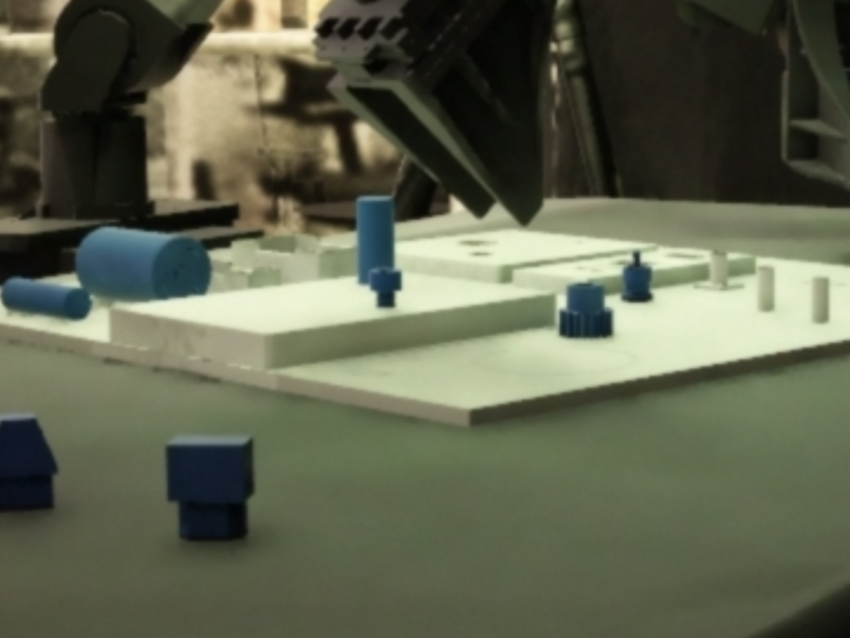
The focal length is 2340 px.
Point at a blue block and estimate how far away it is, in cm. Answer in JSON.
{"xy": [218, 476], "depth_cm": 62.2}
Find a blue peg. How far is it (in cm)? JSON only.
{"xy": [383, 232], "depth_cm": 99.1}
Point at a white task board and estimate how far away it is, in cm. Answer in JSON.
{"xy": [518, 362], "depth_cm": 87.3}
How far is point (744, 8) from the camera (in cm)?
129.2
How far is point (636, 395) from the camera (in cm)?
84.0
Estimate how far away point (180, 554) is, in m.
0.614
